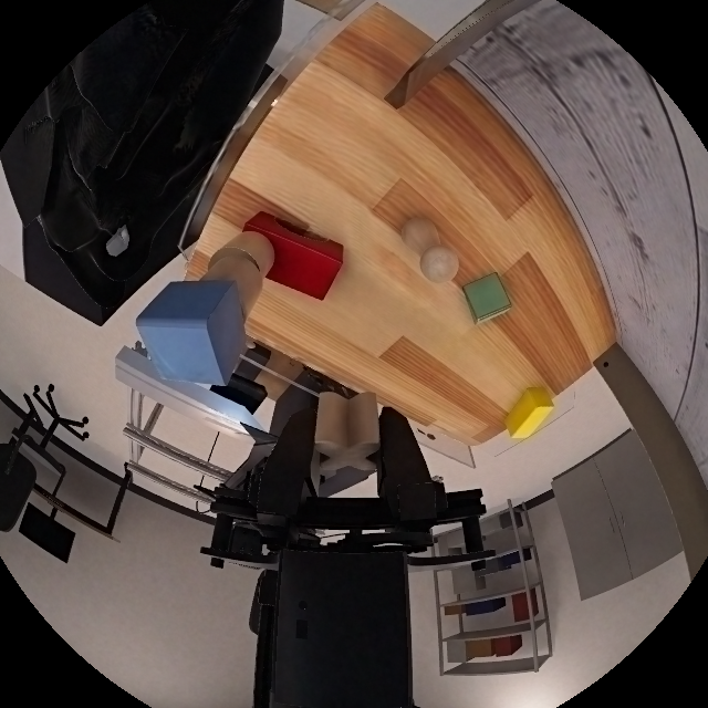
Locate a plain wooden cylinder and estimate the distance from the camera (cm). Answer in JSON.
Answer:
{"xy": [254, 241], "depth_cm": 13.0}

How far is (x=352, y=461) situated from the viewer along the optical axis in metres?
0.11

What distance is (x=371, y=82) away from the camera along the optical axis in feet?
0.35

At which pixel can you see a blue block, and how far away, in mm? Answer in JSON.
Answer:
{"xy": [183, 326], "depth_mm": 75}

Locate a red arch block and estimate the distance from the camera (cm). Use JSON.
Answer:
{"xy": [299, 259], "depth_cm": 15.2}

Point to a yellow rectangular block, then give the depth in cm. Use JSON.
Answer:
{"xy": [531, 416], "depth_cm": 26.2}

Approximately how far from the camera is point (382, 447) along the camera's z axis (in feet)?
0.33

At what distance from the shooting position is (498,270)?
0.18 m

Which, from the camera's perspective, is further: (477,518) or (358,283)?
(358,283)

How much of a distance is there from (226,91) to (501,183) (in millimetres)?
361

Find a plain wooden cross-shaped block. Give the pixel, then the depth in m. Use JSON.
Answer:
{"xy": [346, 440], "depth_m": 0.105}

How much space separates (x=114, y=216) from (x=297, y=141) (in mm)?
206

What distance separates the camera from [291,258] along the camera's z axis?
0.15 meters

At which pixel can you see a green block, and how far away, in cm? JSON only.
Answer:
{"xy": [479, 301], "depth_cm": 19.0}

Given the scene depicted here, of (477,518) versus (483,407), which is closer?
(477,518)

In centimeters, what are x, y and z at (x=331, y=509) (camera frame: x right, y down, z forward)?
(-0.8, 5.5, 8.8)

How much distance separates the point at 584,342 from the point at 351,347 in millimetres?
248

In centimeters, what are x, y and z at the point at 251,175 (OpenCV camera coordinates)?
(-6.4, -11.2, 14.3)

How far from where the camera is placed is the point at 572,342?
0.23 meters

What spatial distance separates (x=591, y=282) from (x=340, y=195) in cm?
22.7

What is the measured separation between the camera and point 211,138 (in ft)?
0.92

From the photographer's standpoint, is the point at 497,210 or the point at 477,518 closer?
the point at 477,518

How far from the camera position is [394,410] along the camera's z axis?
114 millimetres
